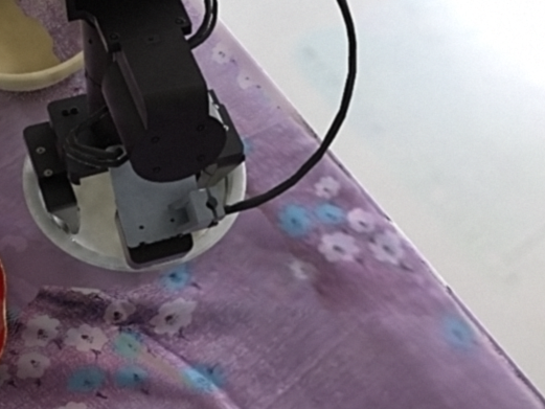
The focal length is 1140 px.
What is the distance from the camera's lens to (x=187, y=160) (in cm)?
64.4

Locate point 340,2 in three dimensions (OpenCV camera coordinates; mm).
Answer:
(45, -134, 755)

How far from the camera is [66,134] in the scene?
73.9cm

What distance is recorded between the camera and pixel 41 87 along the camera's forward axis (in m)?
0.88

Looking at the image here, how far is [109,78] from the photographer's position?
0.64m

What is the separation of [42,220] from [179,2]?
204 mm

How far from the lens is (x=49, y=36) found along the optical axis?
0.91m

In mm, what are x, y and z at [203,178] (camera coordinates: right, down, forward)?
(-49, -19, 803)

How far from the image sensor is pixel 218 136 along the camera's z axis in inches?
25.08

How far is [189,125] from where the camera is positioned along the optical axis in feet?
2.04

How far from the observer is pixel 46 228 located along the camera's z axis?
762mm

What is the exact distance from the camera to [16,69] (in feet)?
2.93

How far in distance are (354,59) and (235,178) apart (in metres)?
0.12

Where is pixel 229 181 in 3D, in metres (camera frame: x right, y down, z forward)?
(-0.031, -0.016, 0.806)

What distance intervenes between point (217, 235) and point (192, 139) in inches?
6.06

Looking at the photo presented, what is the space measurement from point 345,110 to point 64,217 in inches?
7.95

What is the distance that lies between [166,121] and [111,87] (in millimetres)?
51
